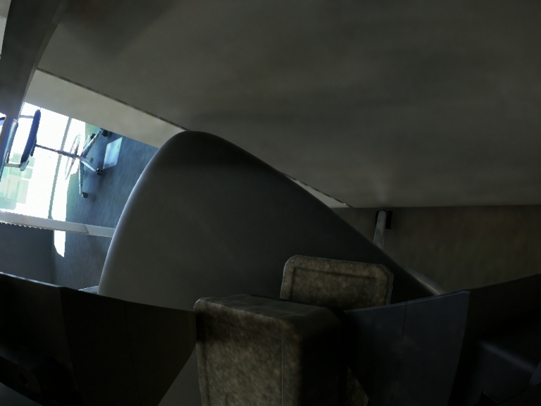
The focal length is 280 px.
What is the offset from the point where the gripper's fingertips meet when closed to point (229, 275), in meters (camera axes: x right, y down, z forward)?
(-0.026, 0.000, 0.075)

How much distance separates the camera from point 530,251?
54.3 centimetres

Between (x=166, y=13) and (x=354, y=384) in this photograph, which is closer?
(x=354, y=384)

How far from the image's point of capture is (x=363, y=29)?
5.73 inches

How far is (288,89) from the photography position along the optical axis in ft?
0.760

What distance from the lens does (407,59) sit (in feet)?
0.541

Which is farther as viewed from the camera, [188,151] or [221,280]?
[188,151]

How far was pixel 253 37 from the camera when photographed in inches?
6.50

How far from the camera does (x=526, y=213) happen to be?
0.567 meters

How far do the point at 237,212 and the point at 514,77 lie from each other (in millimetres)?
245

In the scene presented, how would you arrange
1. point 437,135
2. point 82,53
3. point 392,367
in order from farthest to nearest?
1. point 437,135
2. point 82,53
3. point 392,367

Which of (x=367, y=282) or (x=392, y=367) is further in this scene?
(x=367, y=282)

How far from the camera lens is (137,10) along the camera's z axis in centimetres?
13.3

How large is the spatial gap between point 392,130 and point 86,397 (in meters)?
0.330

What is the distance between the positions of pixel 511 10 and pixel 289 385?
0.213 metres

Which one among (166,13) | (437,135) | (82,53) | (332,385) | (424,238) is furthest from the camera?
(424,238)

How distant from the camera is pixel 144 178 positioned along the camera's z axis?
9.65 inches

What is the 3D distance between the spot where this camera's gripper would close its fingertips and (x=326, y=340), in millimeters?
33

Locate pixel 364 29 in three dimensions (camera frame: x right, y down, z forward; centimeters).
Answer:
(6.0, -11.0, 14.5)

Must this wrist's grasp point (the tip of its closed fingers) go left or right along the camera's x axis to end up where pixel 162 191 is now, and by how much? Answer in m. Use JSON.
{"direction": "left", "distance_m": 0.093}

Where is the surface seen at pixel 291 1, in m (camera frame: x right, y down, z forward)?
(0.012, -0.116, 0.130)

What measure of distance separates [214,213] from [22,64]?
153 mm

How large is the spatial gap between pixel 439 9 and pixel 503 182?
1.542 feet

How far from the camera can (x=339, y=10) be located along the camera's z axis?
5.22 inches

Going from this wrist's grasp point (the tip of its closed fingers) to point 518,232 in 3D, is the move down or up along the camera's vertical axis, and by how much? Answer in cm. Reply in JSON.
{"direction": "down", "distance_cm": 3.7}

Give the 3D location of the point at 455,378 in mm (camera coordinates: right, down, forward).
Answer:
(34, 32, 36)

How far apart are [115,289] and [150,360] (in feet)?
0.768
